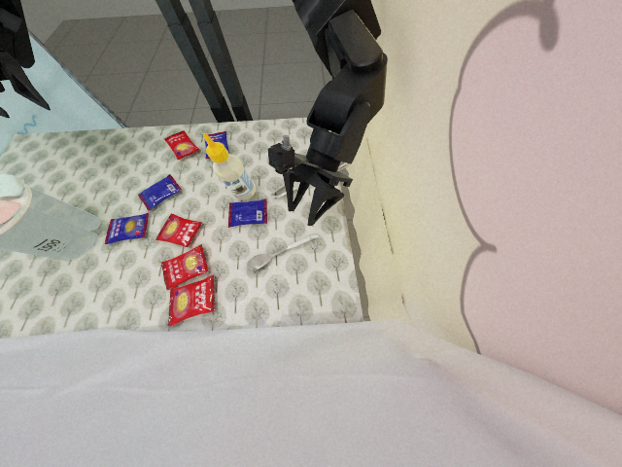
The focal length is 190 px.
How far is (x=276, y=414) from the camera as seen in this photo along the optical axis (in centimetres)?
12.0

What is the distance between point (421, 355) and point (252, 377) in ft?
0.61

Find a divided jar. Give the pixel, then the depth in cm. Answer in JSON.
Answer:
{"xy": [46, 225], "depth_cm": 38.0}

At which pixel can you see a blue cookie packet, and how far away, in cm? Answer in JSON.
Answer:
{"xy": [131, 231], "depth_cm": 46.5}

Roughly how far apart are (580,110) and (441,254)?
187 millimetres

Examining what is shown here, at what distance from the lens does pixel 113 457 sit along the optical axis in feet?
0.33

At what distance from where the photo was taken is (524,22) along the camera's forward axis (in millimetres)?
95

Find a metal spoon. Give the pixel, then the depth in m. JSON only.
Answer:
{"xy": [259, 262], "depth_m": 0.439}

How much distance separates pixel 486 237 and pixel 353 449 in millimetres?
172

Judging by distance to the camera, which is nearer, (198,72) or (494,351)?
(494,351)

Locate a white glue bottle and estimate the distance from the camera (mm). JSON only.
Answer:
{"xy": [228, 175], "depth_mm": 412}

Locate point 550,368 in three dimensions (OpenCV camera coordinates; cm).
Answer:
(16.8, 9.4, 13.5)

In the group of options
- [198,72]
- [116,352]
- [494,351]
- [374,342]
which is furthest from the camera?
[198,72]

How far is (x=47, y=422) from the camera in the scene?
0.13 metres

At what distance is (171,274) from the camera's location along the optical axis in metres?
0.42

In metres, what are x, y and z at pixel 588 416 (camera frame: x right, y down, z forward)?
(0.152, 0.100, 0.105)

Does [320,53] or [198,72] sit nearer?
[320,53]

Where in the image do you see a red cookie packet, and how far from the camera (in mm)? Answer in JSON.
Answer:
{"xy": [194, 267], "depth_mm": 427}

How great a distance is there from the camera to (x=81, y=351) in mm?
296

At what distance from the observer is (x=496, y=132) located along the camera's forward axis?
4.97 inches

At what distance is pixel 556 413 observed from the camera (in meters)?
0.11

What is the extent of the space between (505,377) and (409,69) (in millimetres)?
352
